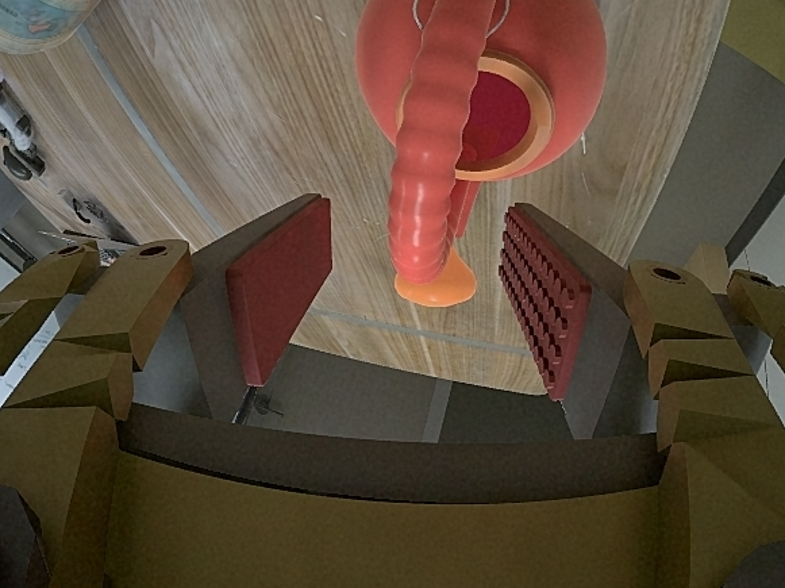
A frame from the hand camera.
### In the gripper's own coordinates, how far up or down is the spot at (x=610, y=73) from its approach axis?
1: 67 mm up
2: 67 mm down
1

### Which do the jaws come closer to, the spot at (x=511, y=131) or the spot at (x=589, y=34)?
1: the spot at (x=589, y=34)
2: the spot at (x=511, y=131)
1

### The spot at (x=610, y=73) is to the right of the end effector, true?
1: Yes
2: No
1

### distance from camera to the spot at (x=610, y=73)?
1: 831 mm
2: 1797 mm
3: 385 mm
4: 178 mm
4

